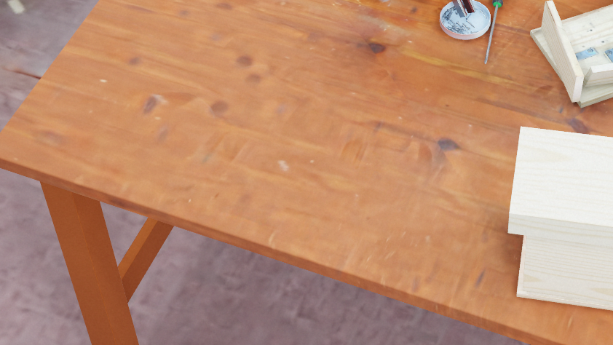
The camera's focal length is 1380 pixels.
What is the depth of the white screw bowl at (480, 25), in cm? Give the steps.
Actual size ≈ 9.6 cm
Edges: (439, 20), (490, 20)
Size in pixels = 490 − 439 = 51 px
Depth = focal length × actual size / size in pixels = 1380 × 9.6 / 51 = 259.8 cm
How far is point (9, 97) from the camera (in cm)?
368.7
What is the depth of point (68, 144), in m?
2.466
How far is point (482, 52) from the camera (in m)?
2.554
